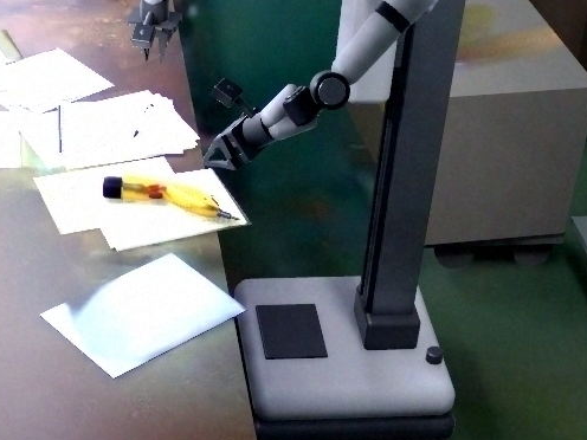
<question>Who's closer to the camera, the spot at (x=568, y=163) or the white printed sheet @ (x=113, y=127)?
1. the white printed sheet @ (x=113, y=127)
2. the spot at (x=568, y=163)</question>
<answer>1</answer>
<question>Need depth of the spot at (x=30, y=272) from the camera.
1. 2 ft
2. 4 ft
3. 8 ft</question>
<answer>3</answer>
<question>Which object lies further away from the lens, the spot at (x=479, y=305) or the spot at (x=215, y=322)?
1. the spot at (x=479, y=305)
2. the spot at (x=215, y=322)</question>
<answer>1</answer>
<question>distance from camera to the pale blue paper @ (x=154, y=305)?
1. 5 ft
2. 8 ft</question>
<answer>2</answer>
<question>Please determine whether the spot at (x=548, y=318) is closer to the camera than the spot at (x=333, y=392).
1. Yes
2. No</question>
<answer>2</answer>
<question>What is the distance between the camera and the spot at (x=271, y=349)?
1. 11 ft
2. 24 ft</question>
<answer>1</answer>
